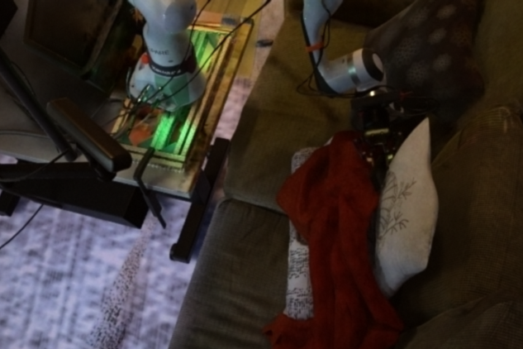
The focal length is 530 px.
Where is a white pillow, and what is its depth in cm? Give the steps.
Pixel: (413, 180)
Edge pixels: (397, 290), (418, 124)
Size in pixels = √((418 - 397)² + (290 - 124)²) = 167 px
True size ≈ 42.7 cm
Depth = focal length × true size / size in pixels = 530 × 42.7 / 167 = 135.5 cm
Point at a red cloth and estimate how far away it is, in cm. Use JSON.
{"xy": [325, 346], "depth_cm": 138.7}
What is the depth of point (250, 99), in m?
1.879
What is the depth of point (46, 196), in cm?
214.9
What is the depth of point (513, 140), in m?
1.293
